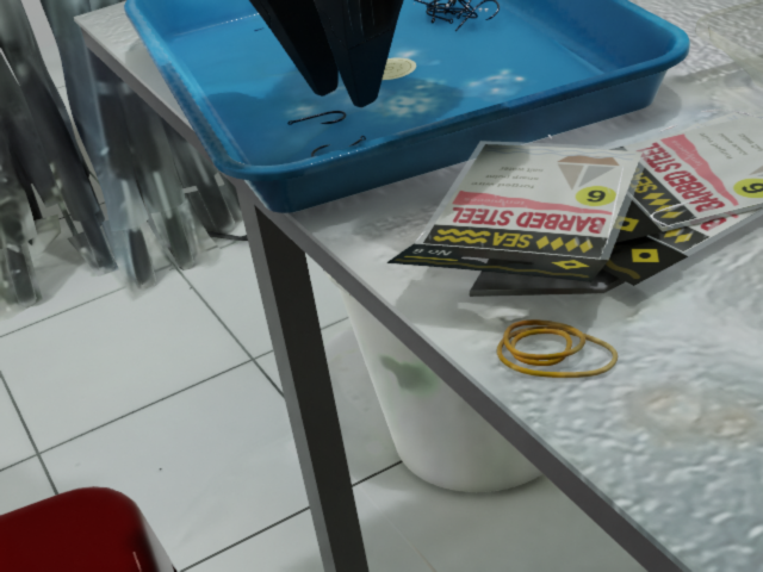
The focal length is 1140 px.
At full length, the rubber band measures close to 3.9cm.
